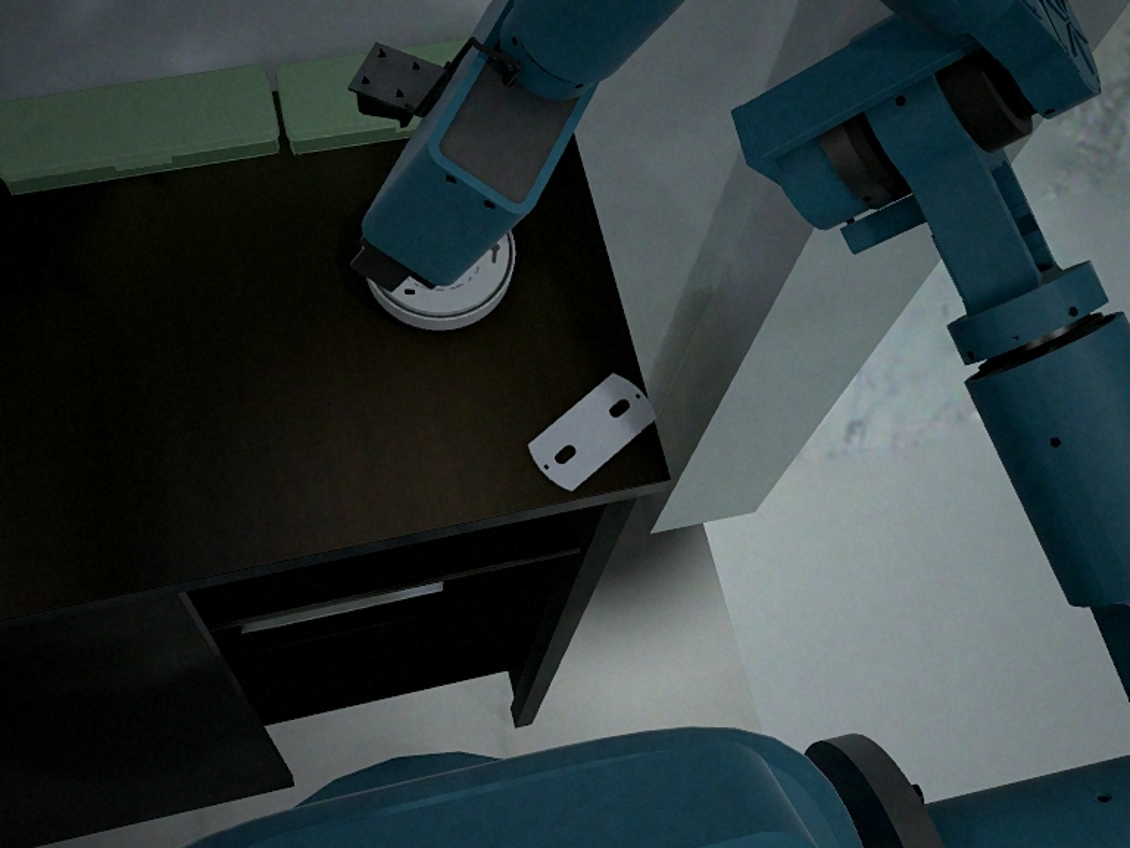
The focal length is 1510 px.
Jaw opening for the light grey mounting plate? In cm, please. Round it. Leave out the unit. 4
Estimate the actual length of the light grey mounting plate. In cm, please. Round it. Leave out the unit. 9
